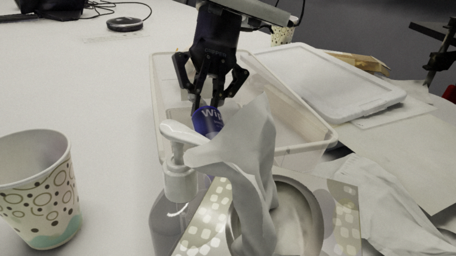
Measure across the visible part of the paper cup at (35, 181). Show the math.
Real size: about 13.2 cm
Endpoints: (27, 128), (46, 249)
Size in the image = sqrt((46 - 27)^2 + (249 - 128)^2) = 122 px
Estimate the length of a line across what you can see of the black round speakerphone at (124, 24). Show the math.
Real size: about 13.3 cm
Endpoints: (106, 24), (142, 24)
Size in the image = 142 - 106 = 36 px
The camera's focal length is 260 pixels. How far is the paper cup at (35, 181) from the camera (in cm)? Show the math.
Distance from the camera = focal length * real size / size in the image = 260 * 13.2 / 122 = 28.1 cm
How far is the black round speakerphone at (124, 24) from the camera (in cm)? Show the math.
Distance from the camera = focal length * real size / size in the image = 260 * 13.3 / 36 = 96.1 cm
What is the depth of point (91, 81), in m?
0.65
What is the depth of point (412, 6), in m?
1.48
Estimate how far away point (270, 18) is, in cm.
38.1
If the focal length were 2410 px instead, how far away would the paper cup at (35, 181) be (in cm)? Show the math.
Distance from the camera = focal length * real size / size in the image = 2410 * 13.2 / 122 = 260.8 cm
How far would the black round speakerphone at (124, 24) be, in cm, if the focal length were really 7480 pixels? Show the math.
Distance from the camera = focal length * real size / size in the image = 7480 * 13.3 / 36 = 2763.4 cm
